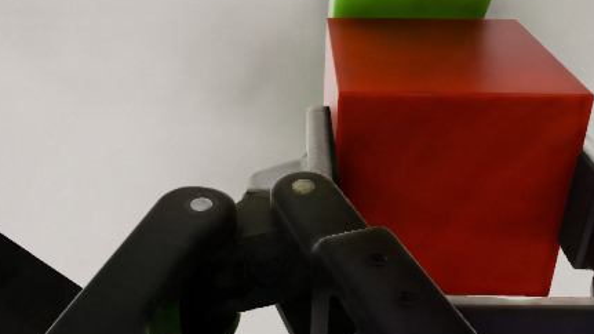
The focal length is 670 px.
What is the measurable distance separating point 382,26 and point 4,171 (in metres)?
0.143

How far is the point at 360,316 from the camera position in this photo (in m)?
0.090

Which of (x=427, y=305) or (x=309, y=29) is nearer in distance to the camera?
(x=427, y=305)

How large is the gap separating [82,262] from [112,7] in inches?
3.94

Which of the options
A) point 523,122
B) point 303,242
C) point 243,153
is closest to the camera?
point 303,242

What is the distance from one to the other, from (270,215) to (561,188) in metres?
0.064

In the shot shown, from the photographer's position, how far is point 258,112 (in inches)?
8.71

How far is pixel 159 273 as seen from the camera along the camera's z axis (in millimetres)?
100

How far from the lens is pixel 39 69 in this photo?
0.702 ft

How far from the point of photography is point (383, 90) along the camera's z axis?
135 mm

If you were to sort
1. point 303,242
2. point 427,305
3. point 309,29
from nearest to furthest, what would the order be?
point 427,305
point 303,242
point 309,29

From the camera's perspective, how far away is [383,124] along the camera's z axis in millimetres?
137

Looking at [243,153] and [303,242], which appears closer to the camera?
[303,242]

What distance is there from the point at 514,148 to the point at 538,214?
0.70 inches

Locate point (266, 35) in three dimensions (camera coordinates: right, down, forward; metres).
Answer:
(-0.009, -0.041, 0.208)

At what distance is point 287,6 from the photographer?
204mm

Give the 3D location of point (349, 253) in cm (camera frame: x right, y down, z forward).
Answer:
(0.8, 1.2, 9.8)

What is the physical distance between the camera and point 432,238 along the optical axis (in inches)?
5.93

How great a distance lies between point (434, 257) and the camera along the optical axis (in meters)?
0.153

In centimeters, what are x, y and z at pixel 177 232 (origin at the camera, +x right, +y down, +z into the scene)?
(-2.0, 1.1, 11.0)

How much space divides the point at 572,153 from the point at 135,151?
14.2 centimetres

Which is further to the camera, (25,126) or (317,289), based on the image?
(25,126)

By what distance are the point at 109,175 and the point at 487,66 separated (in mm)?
139
